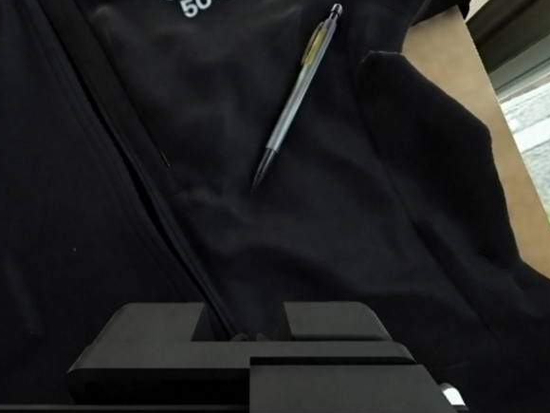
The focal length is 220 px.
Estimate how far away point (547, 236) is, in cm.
19.8
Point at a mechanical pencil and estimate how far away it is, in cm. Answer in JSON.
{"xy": [290, 106], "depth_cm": 16.0}
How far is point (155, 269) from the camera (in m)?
0.164
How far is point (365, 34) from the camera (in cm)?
16.1
